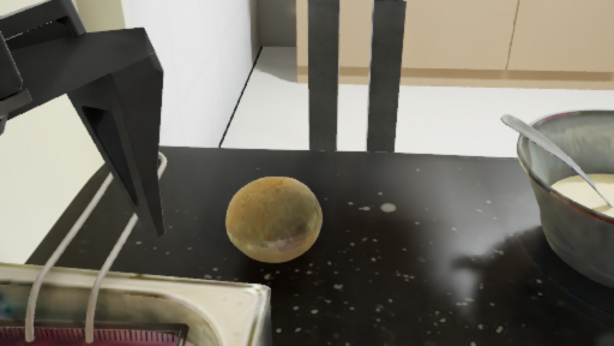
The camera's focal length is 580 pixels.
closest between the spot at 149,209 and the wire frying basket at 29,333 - the spot at 149,209
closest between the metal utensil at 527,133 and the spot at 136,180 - the spot at 136,180
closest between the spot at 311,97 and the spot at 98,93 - the spot at 98,93
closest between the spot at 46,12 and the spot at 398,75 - the spot at 46,12
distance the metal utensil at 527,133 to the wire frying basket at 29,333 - 0.402 m
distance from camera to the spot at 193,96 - 1.955 m
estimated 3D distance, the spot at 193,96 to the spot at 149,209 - 1.772 m
